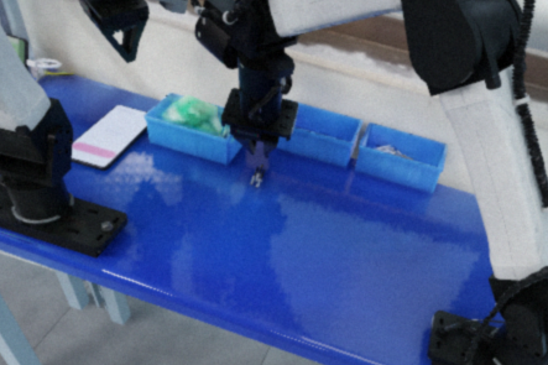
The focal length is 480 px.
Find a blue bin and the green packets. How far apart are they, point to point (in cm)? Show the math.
Blue bin: at (423, 171), depth ≈ 77.3 cm
Green packets: at (205, 116), depth ≈ 77.0 cm
Difference across the image ≈ 36.4 cm
Depth difference = 77.3 − 77.0 = 0.3 cm
Total distance = √(difference across the image² + depth difference²) = √(36.4² + 0.3²) = 36.4 cm
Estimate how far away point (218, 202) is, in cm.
71.3
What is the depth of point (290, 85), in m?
0.70
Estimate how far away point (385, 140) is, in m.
0.84
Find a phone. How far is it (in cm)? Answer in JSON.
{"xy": [108, 146], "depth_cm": 75.5}
